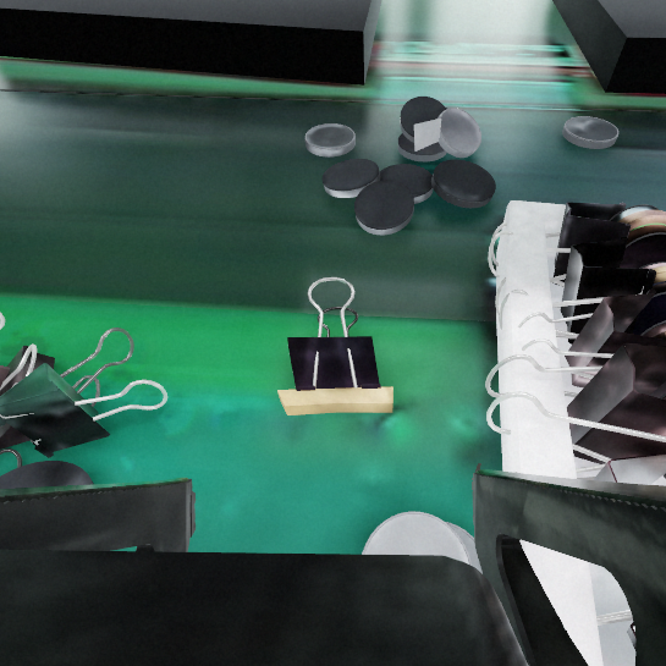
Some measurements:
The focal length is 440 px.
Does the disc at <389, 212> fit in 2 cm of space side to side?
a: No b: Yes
a: No
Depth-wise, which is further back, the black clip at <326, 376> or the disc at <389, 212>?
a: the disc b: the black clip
a: the disc
